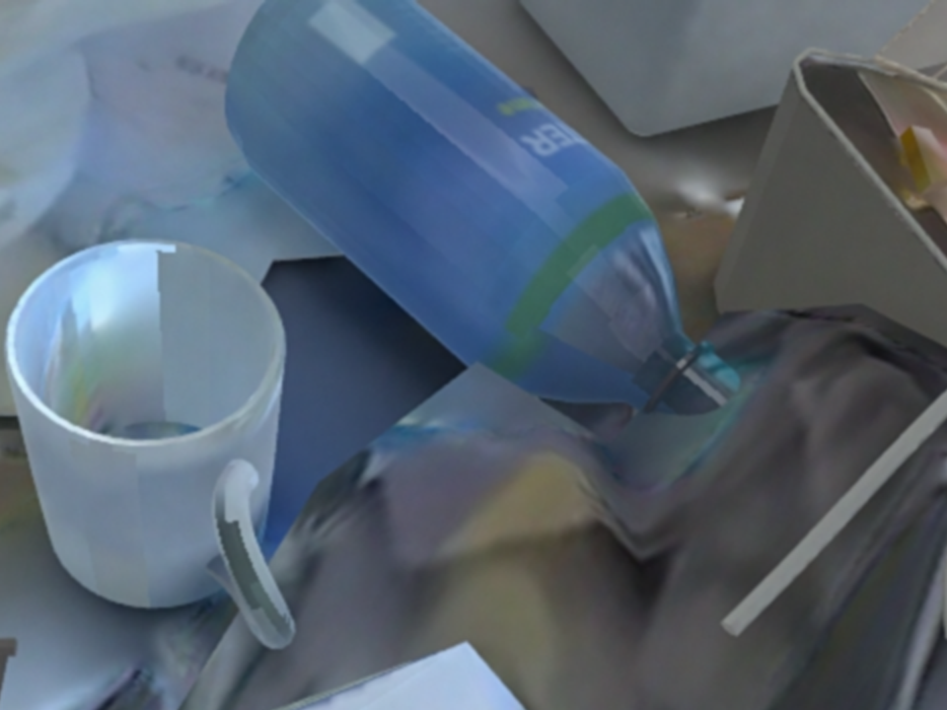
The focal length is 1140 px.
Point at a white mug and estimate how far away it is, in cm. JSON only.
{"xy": [158, 464], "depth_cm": 29.7}
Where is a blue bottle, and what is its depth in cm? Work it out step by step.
Location: (573, 271)
Edges: (258, 9), (676, 387)
Size in pixels = sqrt((676 - 258)^2 + (387 - 9)^2) = 564 px
Real size ≈ 19.3 cm
Distance from the camera = focal length * real size / size in pixels = 1140 * 19.3 / 564 = 39.0 cm
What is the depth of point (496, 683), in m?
0.229
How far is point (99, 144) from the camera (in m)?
0.455
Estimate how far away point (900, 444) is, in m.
0.307
